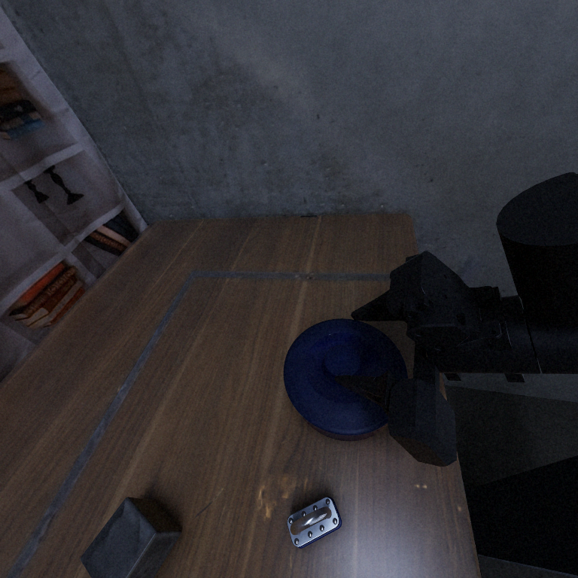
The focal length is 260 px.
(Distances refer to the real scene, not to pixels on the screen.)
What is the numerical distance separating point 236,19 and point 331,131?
23.9cm

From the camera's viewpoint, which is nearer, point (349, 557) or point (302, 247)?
point (349, 557)

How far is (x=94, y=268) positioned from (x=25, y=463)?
435 millimetres

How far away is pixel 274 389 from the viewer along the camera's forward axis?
376mm

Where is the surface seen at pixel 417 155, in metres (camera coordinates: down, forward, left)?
(-0.273, 0.523, -0.262)

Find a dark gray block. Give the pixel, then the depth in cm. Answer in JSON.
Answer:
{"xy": [122, 539], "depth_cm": 24.6}

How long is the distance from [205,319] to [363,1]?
1.888 ft

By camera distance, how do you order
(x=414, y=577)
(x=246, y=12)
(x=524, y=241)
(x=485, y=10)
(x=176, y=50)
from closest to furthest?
(x=524, y=241) → (x=414, y=577) → (x=485, y=10) → (x=246, y=12) → (x=176, y=50)

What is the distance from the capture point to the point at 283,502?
0.943 feet

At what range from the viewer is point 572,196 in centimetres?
12.5

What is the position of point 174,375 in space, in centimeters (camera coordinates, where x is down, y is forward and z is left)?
(14.1, 41.9, 18.7)

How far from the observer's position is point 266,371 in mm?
398

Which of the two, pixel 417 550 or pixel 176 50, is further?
pixel 176 50

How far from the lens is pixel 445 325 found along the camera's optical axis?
152mm

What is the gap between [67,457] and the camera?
0.358 m

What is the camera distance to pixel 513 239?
129mm

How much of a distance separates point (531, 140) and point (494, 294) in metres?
0.483

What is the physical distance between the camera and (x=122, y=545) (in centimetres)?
24.3
